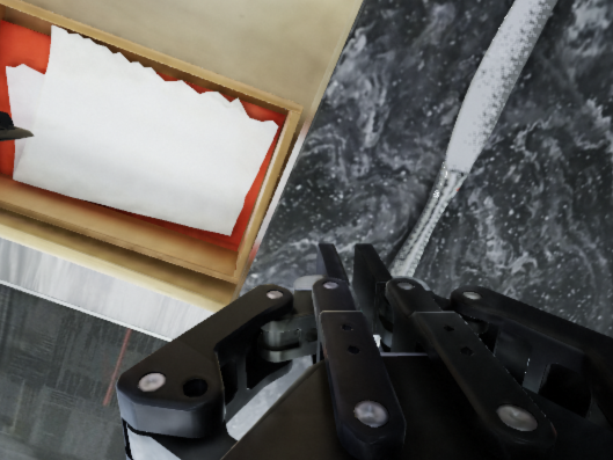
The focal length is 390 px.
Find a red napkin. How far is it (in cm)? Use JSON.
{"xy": [12, 38], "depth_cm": 31.8}
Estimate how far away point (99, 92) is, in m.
0.326
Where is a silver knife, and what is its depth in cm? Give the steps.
Location: (511, 60)
Opposite edges: (463, 101), (498, 119)
Apparent size = √((498 - 463)² + (119 - 101)²) = 39 px
Actual size ≈ 2.0 cm
Distance = focal length · actual size / apparent size = 390 · 2.0 / 39 = 20.0 cm
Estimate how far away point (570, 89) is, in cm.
19.0
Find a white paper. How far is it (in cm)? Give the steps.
Location: (118, 138)
Opposite edges: (8, 91), (250, 188)
Apparent size = √((250 - 8)² + (188 - 91)²) = 261 px
Actual size ≈ 22.0 cm
Distance = focal length · actual size / apparent size = 390 · 22.0 / 261 = 32.9 cm
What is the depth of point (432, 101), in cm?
19.4
